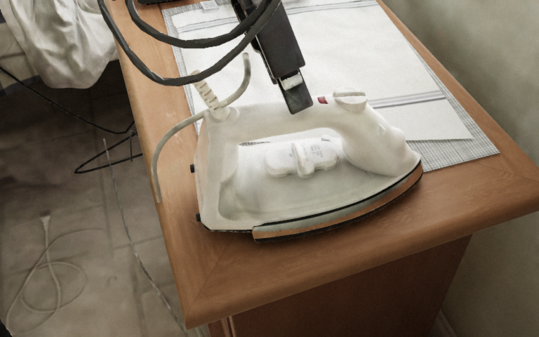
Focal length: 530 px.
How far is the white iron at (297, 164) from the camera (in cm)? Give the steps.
Physical size ≈ 24.2 cm
Edges: (193, 159), (423, 170)
Size in the image = √((423 - 193)² + (170 - 159)²) = 230 px
Distance = focal length · physical size / size in the image = 530 · 24.2 / 230 = 55.8 cm
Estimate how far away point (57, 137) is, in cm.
158.3
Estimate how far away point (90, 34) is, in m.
1.122
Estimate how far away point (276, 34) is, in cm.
39.2
